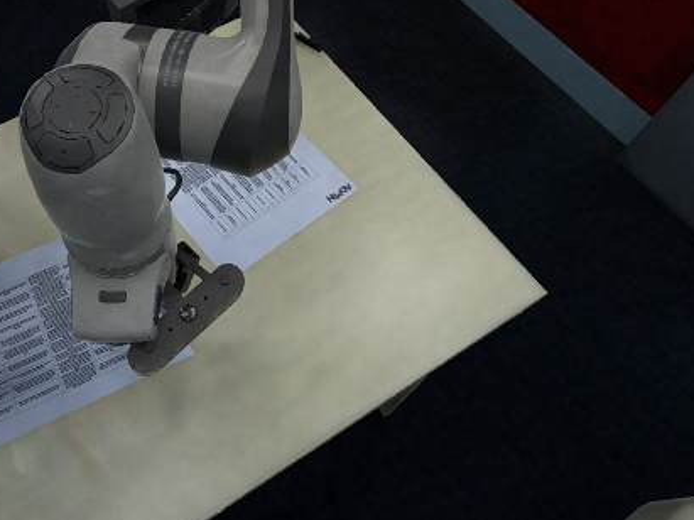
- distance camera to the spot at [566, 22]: 182 cm
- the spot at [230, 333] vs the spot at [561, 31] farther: The spot at [561, 31]
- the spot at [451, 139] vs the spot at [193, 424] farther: The spot at [451, 139]
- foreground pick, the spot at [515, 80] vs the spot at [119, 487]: The spot at [119, 487]
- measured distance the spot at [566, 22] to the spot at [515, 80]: 20 cm
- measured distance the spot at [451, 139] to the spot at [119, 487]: 146 cm
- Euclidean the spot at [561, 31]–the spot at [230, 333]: 158 cm
